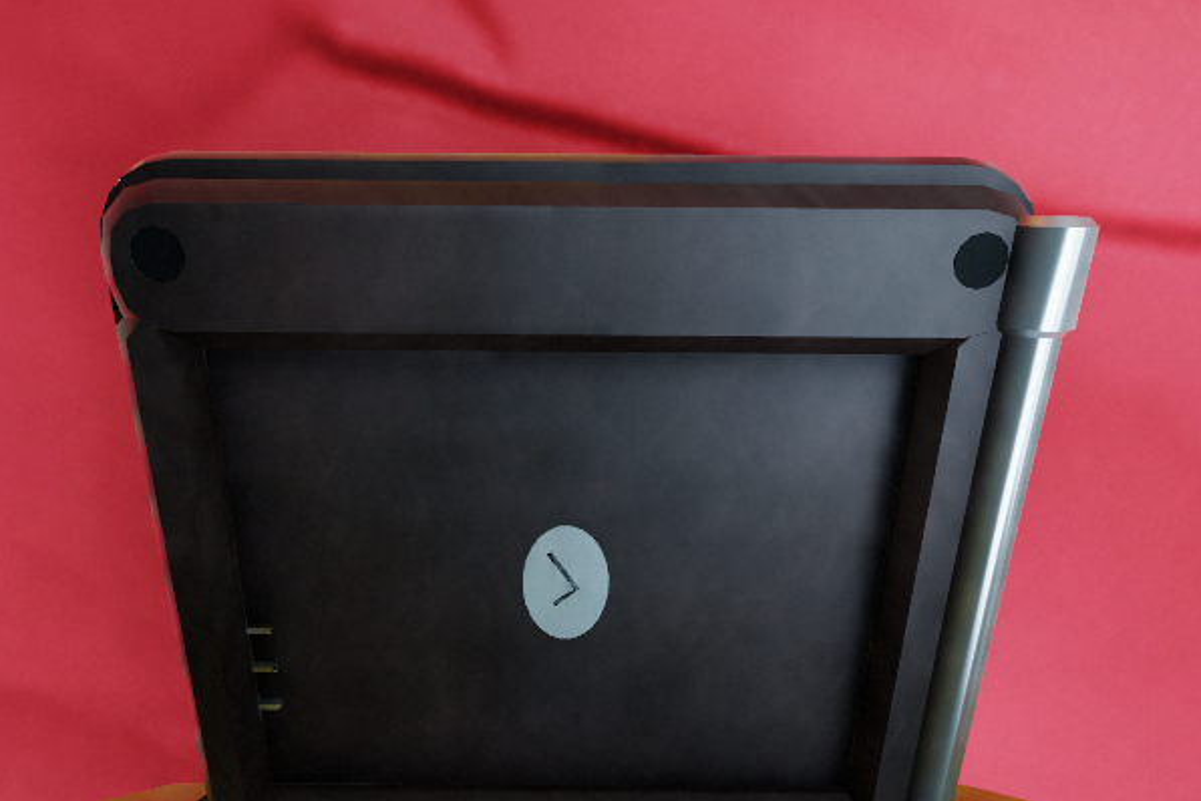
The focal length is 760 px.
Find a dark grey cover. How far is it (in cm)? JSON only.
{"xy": [469, 552], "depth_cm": 6.4}
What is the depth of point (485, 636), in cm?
6.7
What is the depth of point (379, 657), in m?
0.068
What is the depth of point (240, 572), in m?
0.065
